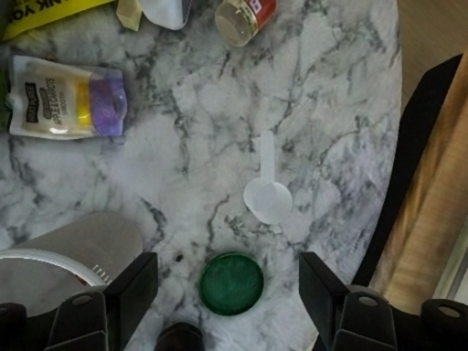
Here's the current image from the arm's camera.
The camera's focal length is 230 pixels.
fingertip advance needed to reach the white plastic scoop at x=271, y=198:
17.8cm.
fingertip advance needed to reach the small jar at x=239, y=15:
11.6cm.
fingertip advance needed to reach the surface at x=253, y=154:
17.3cm.
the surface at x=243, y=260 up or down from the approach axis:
Down.
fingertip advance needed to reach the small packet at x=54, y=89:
11.0cm.
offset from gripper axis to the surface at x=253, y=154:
2.7cm right; 6.2cm up.
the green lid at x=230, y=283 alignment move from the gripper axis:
0.2cm left; 10.7cm down.
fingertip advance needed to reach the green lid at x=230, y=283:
17.5cm.
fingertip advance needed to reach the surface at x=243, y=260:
17.7cm.
